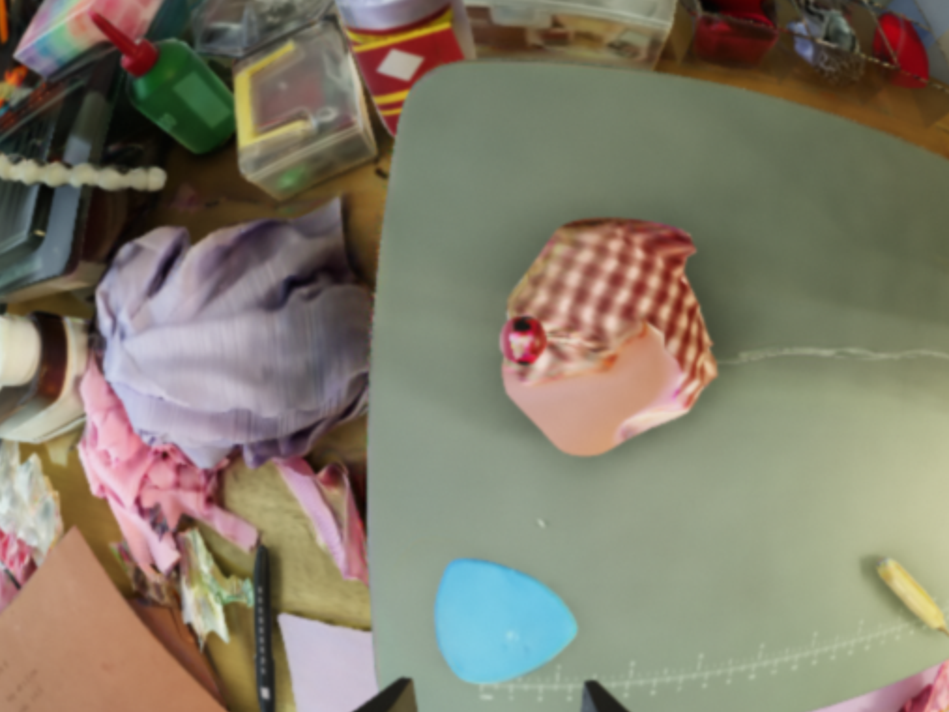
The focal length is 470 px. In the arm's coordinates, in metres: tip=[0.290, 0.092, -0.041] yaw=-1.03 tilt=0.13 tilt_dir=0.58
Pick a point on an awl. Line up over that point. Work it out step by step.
Awl: at (921, 608)
Where the gripper would land: (503, 626)
Offset right in the image ~ 0.173 m
Offset up in the image ~ -0.019 m, ignoring height (the point only appears above the landing spot because of the viewpoint)
Image right, in the arm's axes = (cos(yaw), sin(yaw)) = (cos(-1.03), sin(-1.03)) = (0.515, -0.857)
Image up, in the arm's axes = (-sin(yaw), cos(yaw)) = (0.857, 0.515)
Move = offset right * image right + offset up * image up = 0.173 * (0.515, -0.857) + (-0.019) * (0.857, 0.515) = (0.073, -0.158) m
New position = tip + move = (0.290, 0.092) + (0.073, -0.158) = (0.363, -0.066) m
Distance to move = sqrt(0.073**2 + (-0.158)**2) = 0.174 m
Already lined up (within 0.02 m)? 0.174 >= 0.02, so no
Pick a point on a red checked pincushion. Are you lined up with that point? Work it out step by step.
Red checked pincushion: at (620, 330)
Where the gripper would land: (503, 626)
Offset right in the image ~ 0.028 m
Offset up in the image ~ 0.088 m
Image right, in the arm's axes = (cos(yaw), sin(yaw)) = (cos(-1.03), sin(-1.03)) = (0.515, -0.857)
Image up, in the arm's axes = (-sin(yaw), cos(yaw)) = (0.857, 0.515)
Move = offset right * image right + offset up * image up = 0.028 * (0.515, -0.857) + 0.088 * (0.857, 0.515) = (0.090, 0.021) m
New position = tip + move = (0.290, 0.092) + (0.090, 0.021) = (0.380, 0.113) m
Distance to move = sqrt(0.090**2 + 0.021**2) = 0.092 m
Lined up (within 0.02 m)? 0.092 >= 0.02, so no
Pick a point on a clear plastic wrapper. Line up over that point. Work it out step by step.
Clear plastic wrapper: at (14, 497)
Where the gripper would land: (503, 626)
Offset right in the image ~ -0.357 m
Offset up in the image ~ -0.006 m, ignoring height (the point only appears above the landing spot because of the viewpoint)
Image right, in the arm's axes = (cos(yaw), sin(yaw)) = (cos(-1.03), sin(-1.03)) = (0.515, -0.857)
Image up, in the arm's axes = (-sin(yaw), cos(yaw)) = (0.857, 0.515)
Move = offset right * image right + offset up * image up = -0.357 * (0.515, -0.857) + (-0.006) * (0.857, 0.515) = (-0.189, 0.303) m
New position = tip + move = (0.290, 0.092) + (-0.189, 0.303) = (0.101, 0.395) m
Distance to move = sqrt((-0.189)**2 + 0.303**2) = 0.357 m
Already lined up (within 0.02 m)? 0.357 >= 0.02, so no
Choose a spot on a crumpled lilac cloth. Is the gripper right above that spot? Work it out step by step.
Crumpled lilac cloth: at (234, 341)
Where the gripper would land: (503, 626)
Offset right in the image ~ -0.120 m
Offset up in the image ~ 0.097 m
Image right, in the arm's axes = (cos(yaw), sin(yaw)) = (cos(-1.03), sin(-1.03)) = (0.515, -0.857)
Image up, in the arm's axes = (-sin(yaw), cos(yaw)) = (0.857, 0.515)
Move = offset right * image right + offset up * image up = -0.120 * (0.515, -0.857) + 0.097 * (0.857, 0.515) = (0.021, 0.153) m
New position = tip + move = (0.290, 0.092) + (0.021, 0.153) = (0.311, 0.245) m
Distance to move = sqrt(0.021**2 + 0.153**2) = 0.154 m
Lined up (within 0.02 m)? 0.154 >= 0.02, so no
